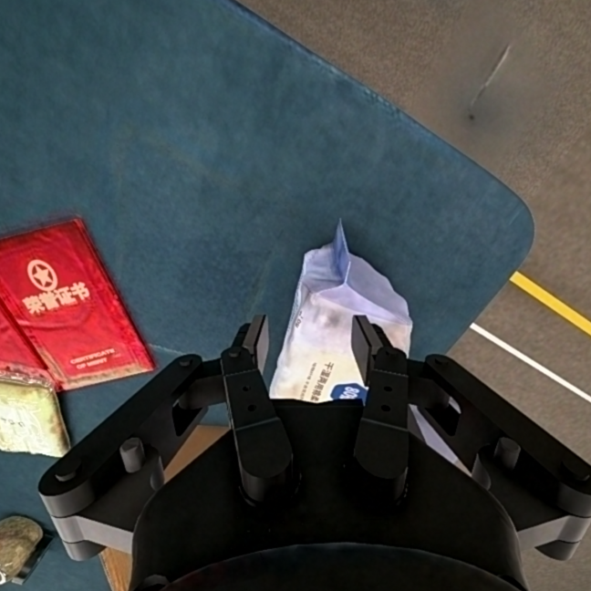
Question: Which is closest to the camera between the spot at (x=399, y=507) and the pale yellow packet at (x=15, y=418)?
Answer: the spot at (x=399, y=507)

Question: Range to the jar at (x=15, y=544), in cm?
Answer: 51.0 centimetres from the camera.

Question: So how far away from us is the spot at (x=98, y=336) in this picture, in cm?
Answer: About 38.7 centimetres.

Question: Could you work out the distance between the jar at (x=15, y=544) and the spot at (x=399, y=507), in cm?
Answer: roughly 78.6 centimetres

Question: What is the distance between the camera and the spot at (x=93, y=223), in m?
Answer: The depth is 0.338 metres.

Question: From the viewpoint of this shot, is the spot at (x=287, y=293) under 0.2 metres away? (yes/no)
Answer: No

